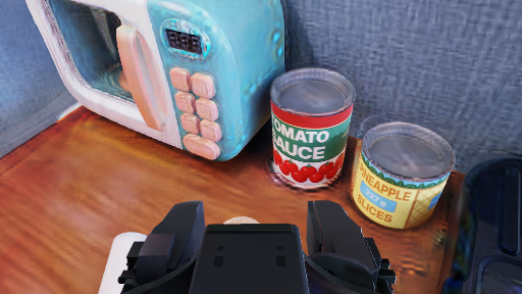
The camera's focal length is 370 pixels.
> What side-to-side motion aligns the claw with the yellow pineapple can at (411, 156)?
Right: 11.8 centimetres.
> If you want to line up with the spot at (133, 63), is it a left or a right move?
Left.
> Robot: what's my move to the spot at (482, 118) in my own frame, on all axes?
Right: 18.1 centimetres; up: 0.3 centimetres; forward: 12.9 centimetres.
> how far is the tomato sauce can at (302, 133) off the gripper centerline, left or right?
Right: 3.5 centimetres.
> What forward distance along the gripper's pointing direction separates the fingertips from the yellow pineapple can at (411, 156)?
10.6 centimetres.
> In the wrist camera image, does the gripper need to move up or down to point straight at the spot at (133, 63)?
Up.
